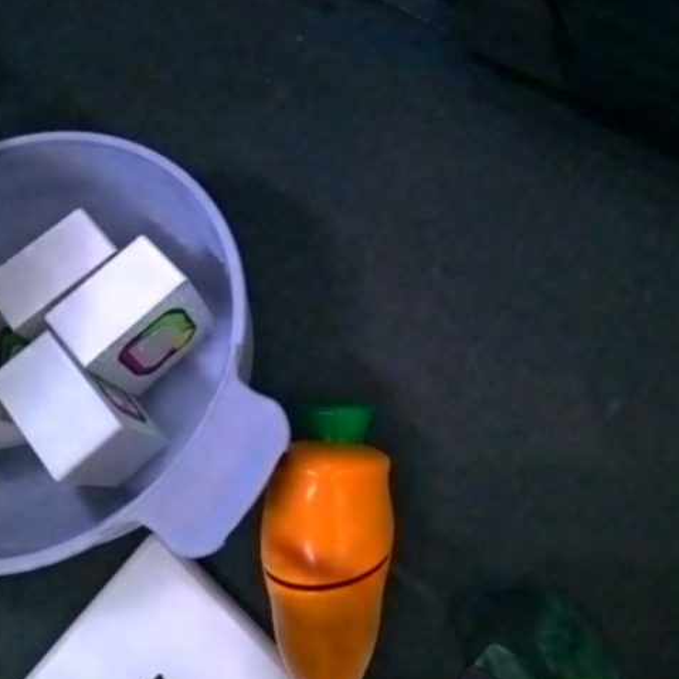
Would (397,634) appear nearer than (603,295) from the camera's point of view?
Yes

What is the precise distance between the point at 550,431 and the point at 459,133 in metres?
0.121

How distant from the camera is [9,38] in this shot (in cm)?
22.0

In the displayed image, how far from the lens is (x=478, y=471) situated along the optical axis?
0.528 feet

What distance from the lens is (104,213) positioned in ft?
0.543

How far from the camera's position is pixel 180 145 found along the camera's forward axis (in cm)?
20.0

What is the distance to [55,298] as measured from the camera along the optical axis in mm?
129

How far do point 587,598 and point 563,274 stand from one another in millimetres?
104

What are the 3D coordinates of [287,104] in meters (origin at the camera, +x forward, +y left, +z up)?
(0.208, 0.025, 0.102)

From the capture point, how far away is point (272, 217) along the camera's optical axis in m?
0.190

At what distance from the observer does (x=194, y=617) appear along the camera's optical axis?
0.140 metres

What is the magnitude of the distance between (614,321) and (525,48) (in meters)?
0.103

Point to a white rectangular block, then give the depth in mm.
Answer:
(114, 427), 118 mm

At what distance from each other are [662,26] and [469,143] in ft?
0.212

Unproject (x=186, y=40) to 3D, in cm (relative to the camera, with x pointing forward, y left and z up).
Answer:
(22.0, 7.4, 14.1)

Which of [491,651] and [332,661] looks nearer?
[332,661]

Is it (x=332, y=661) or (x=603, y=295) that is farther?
(x=603, y=295)

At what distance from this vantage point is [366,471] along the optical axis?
0.410ft
